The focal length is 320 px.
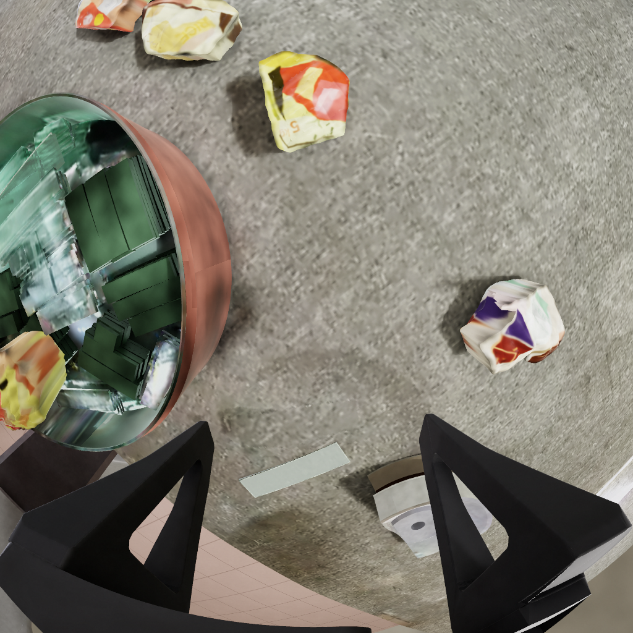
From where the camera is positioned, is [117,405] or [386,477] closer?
[117,405]

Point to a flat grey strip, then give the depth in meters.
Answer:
(266, 484), 0.249 meters

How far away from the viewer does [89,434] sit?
175mm

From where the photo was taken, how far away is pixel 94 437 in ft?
0.564

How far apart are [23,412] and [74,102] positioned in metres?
0.178

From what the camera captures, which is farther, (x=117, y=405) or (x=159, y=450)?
(x=117, y=405)

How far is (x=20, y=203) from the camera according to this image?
131mm

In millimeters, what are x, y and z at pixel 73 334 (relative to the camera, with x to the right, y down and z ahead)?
(-176, 13, 184)

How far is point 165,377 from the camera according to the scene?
0.573 feet

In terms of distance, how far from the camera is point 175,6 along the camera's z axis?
0.394 ft

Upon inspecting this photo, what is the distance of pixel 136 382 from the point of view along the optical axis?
175 millimetres

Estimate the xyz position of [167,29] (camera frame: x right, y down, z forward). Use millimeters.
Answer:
(-93, -180, 126)

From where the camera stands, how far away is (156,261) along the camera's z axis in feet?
0.510

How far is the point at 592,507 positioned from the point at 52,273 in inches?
10.02

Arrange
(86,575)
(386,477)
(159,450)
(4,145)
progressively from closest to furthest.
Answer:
1. (86,575)
2. (159,450)
3. (4,145)
4. (386,477)

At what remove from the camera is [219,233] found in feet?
0.602

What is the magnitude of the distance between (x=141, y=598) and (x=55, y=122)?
250 millimetres

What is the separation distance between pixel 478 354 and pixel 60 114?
324 millimetres
